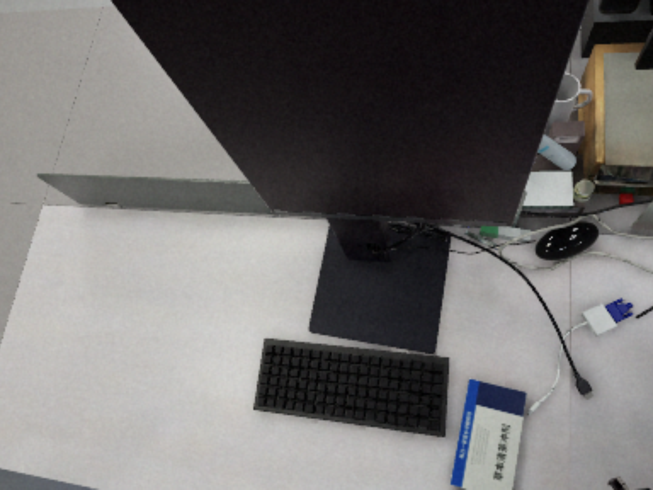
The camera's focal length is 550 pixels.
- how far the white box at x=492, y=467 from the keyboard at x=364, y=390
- 24.7 centimetres
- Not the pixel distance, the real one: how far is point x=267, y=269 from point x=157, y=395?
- 34.5 centimetres
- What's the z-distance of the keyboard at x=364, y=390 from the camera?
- 101.2 centimetres
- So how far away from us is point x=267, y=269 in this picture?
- 115.6 centimetres
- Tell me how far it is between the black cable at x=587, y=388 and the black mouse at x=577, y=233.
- 27.3 centimetres
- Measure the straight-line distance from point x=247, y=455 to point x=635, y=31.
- 110.4 centimetres
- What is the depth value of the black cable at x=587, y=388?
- 95.8 centimetres
